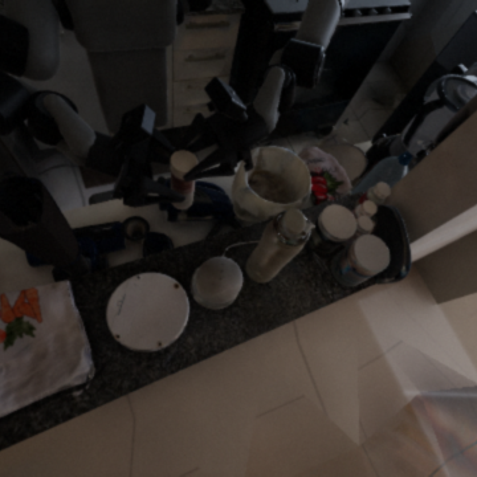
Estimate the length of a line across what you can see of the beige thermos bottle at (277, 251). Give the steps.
Real span ≈ 6.7 cm
Edges: (261, 239), (289, 260)
Span in pixels = sqrt((289 - 261)^2 + (260 - 239)^2) = 35 px
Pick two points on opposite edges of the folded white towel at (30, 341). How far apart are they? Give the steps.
Real span ≈ 20.6 cm
Edges: (20, 290), (42, 397)
Span in pixels = sqrt((42 - 20)^2 + (397 - 290)^2) = 109 px
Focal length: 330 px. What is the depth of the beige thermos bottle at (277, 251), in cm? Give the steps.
Depth = focal length * real span / span in pixels = 330 * 6.7 / 35 = 63.2 cm
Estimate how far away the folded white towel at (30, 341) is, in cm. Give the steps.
Depth = focal length * real span / span in pixels = 330 * 20.6 / 109 = 62.4 cm
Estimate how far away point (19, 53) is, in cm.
54.6
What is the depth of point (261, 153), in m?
0.908
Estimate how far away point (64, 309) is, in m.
0.644
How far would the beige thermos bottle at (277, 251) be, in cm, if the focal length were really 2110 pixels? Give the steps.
Depth = focal length * real span / span in pixels = 2110 * 6.7 / 35 = 403.9 cm
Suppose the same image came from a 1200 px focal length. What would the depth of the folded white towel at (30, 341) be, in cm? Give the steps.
Depth = focal length * real span / span in pixels = 1200 * 20.6 / 109 = 226.8 cm
